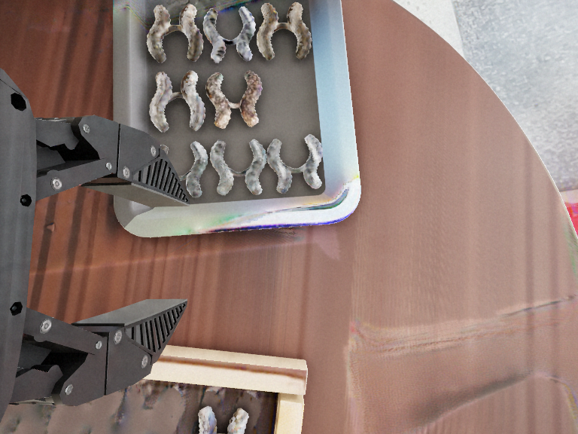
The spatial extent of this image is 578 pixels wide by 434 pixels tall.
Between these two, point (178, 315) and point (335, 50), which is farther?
point (335, 50)

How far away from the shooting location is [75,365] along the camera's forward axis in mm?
104

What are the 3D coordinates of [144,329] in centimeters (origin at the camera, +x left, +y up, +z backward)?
(7.1, -5.5, -14.6)

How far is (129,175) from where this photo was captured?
0.135 metres

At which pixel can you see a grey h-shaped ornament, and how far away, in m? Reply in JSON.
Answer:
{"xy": [225, 173], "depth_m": 0.256}

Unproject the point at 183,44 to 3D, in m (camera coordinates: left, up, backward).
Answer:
(0.098, 0.161, -0.276)

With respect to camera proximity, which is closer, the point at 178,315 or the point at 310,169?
the point at 178,315

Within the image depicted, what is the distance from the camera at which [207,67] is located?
10.79 inches

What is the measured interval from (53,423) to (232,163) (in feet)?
0.825

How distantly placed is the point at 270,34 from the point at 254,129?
8.7 centimetres

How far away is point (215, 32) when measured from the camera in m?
0.272

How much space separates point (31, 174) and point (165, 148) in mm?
198

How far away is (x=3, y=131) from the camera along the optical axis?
6.4 cm

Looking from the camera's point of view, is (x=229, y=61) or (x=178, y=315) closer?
(x=178, y=315)

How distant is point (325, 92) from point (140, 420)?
31.6 cm

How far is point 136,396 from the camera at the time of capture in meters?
0.238

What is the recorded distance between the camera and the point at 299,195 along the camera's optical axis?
0.262m

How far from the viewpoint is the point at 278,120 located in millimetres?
270
